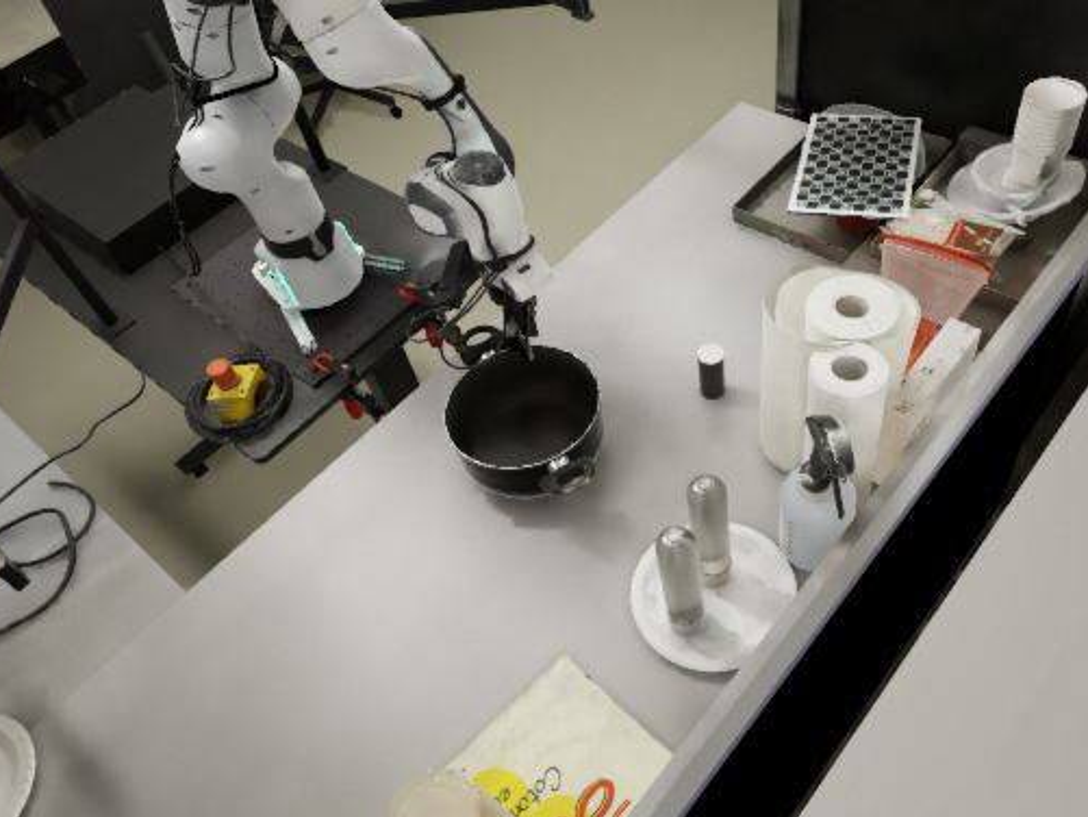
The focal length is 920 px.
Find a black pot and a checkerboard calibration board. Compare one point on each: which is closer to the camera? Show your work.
Black pot: at (522, 418), depth ≈ 150.4 cm
Checkerboard calibration board: at (848, 151), depth ≈ 166.3 cm
Depths: 150.4 < 166.3
Closer to the camera: black pot
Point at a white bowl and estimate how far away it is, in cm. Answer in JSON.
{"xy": [993, 161], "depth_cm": 157.2}
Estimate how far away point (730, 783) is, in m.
1.305
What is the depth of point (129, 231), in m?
1.791
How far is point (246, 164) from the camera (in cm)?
135.1
